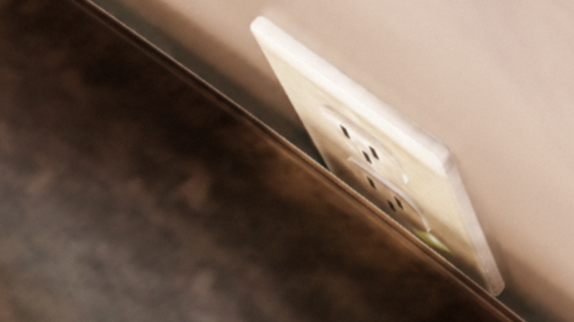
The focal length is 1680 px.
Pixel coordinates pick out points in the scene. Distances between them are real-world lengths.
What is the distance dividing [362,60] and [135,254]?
100 mm

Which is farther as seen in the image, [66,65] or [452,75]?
[66,65]

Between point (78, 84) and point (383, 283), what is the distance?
0.131 m

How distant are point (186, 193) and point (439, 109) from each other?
0.106m

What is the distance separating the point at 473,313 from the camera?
1.669ft

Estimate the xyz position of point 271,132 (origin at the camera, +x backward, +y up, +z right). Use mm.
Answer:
(-558, 9, -5)

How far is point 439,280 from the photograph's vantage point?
0.516m

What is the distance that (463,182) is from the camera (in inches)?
20.14

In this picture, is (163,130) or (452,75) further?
(163,130)

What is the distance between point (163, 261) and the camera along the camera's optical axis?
0.523 meters

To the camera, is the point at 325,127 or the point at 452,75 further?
the point at 325,127

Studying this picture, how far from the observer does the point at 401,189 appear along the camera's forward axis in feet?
1.821

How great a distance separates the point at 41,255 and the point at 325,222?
9.1 centimetres

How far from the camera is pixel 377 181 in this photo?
0.565 metres

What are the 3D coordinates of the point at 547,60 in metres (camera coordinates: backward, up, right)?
(-0.370, 0.022, 0.057)

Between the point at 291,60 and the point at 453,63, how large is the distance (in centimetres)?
10.7

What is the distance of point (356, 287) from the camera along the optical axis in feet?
1.679

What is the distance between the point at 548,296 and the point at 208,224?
11.4 cm

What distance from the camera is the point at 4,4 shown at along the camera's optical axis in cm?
59.6

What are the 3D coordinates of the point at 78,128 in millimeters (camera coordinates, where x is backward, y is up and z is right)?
(-557, 11, -69)

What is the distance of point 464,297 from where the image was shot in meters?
0.513
